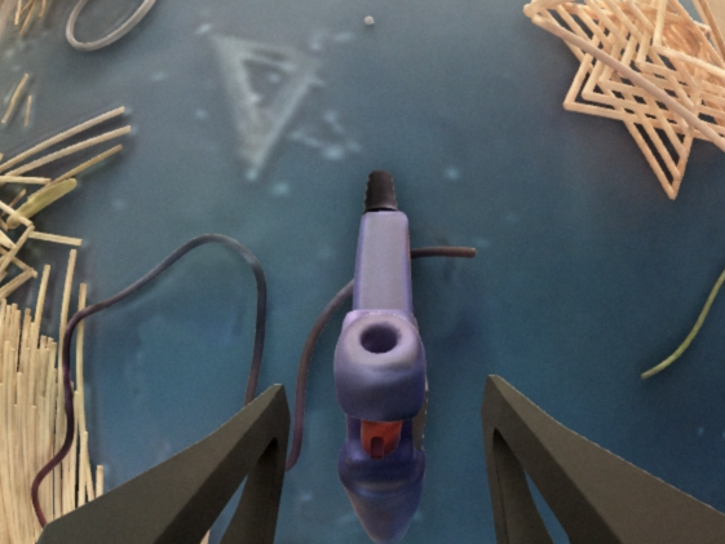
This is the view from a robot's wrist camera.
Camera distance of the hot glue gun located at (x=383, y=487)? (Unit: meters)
0.109
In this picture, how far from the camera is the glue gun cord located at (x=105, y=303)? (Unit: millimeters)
193
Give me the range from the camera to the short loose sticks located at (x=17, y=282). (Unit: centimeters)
19.8
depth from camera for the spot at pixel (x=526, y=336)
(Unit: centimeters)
17.9
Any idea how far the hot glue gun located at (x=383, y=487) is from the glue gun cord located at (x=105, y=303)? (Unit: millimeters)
171
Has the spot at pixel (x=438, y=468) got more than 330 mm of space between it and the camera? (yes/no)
no
